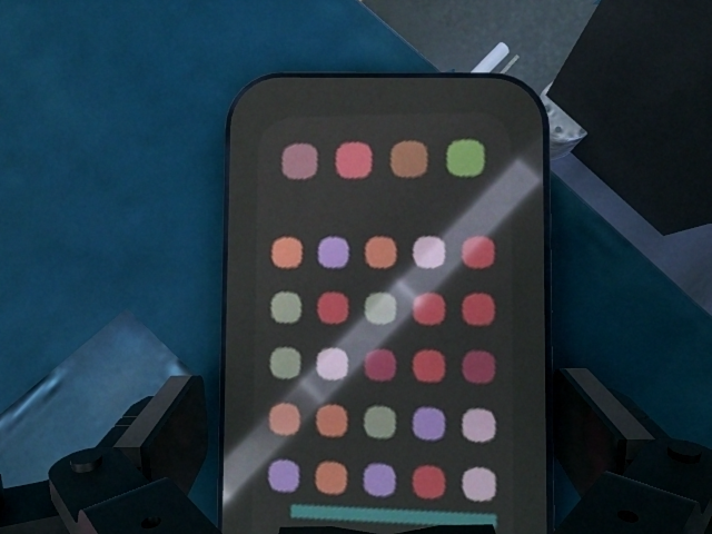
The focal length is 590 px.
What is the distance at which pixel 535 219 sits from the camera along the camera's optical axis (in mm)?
144

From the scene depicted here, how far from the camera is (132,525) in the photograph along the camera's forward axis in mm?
76

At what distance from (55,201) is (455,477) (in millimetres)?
133

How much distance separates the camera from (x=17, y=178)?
171mm

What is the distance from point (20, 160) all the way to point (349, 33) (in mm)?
102

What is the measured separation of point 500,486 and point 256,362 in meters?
0.067

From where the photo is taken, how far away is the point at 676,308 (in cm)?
14.8

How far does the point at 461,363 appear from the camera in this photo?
5.69 inches

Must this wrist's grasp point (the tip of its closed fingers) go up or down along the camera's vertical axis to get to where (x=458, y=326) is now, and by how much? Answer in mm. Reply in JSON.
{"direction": "up", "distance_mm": 19}

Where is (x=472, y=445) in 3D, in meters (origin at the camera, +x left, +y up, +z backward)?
(-0.028, -0.043, -0.143)

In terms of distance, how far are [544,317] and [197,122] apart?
4.20 inches

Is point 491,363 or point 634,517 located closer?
point 634,517

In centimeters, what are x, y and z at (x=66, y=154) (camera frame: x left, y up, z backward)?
(8.3, 3.2, -17.0)

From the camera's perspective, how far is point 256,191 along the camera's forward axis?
15.3cm

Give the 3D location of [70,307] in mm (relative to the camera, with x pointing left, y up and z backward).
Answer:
(81, -11, -167)

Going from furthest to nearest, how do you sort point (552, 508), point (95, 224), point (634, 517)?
point (95, 224) → point (552, 508) → point (634, 517)

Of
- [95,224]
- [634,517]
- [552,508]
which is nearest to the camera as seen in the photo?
[634,517]

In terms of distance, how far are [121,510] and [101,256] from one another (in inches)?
4.04

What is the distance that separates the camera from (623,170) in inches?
16.93

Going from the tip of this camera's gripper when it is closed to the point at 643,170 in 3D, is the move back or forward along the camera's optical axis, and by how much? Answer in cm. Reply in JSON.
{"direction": "forward", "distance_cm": 25.3}

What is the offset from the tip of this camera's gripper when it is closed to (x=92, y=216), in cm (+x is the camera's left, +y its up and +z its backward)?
(8.0, 4.8, -1.6)

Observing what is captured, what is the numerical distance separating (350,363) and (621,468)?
6.5 centimetres

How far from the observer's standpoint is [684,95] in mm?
303

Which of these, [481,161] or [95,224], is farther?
[95,224]

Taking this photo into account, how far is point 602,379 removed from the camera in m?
0.150

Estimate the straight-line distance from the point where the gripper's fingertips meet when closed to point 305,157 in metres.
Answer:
0.064
